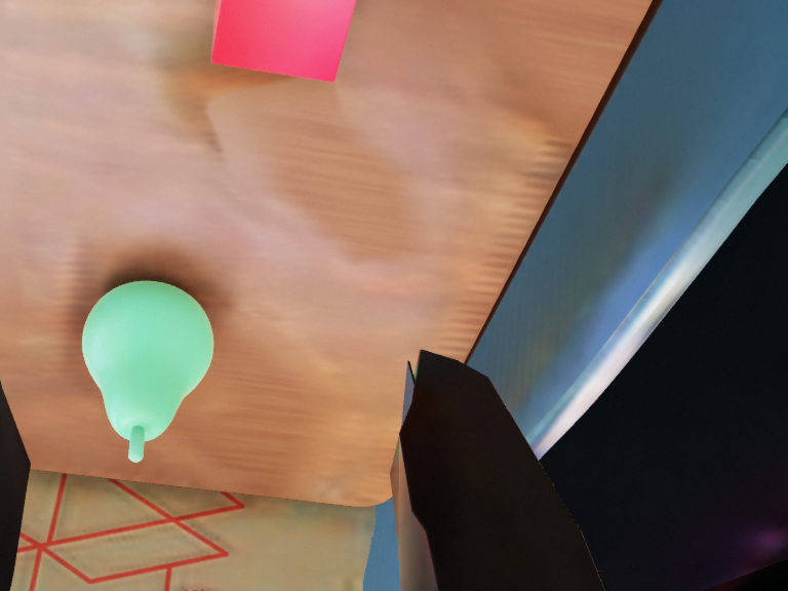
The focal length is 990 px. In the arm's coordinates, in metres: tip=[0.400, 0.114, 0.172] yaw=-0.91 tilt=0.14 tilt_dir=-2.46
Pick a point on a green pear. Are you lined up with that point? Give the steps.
Green pear: pixel (153, 332)
Where the gripper would land: (226, 19)
Gap right in the image: about -0.024 m
Gap up in the image: about -0.102 m
Image right, in the arm's axes = (cos(yaw), sin(yaw)) = (cos(-0.91), sin(-0.91)) = (0.614, -0.790)
Image up, in the arm's axes = (-sin(yaw), cos(yaw)) = (0.790, 0.614)
Move = gap right * image right + gap up * image up = -0.024 * (0.614, -0.790) + (-0.102) * (0.790, 0.614) = (-0.095, -0.044) m
Goal = tip + move = (0.400, 0.114) + (-0.095, -0.044) = (0.305, 0.070) m
Distance to move = sqrt((-0.095)^2 + (-0.044)^2) = 0.105 m
Lined up (within 0.02 m)? 0.105 >= 0.02, so no
